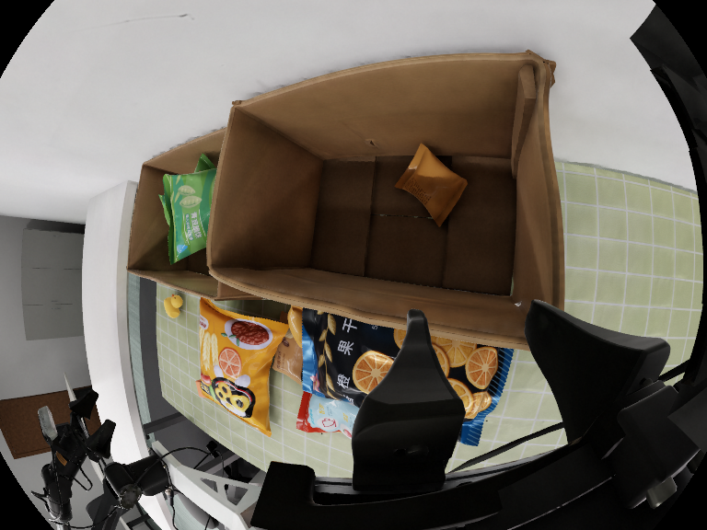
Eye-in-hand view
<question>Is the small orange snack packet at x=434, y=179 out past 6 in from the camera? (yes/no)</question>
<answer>yes</answer>
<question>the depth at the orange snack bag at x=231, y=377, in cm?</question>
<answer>35.1 cm</answer>
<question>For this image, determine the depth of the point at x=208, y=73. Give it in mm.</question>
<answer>184 mm</answer>
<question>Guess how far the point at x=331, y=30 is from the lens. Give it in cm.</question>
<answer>14.2 cm</answer>
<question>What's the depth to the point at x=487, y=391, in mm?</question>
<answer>218 mm</answer>
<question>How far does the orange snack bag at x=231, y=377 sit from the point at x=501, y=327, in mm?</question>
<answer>357 mm</answer>
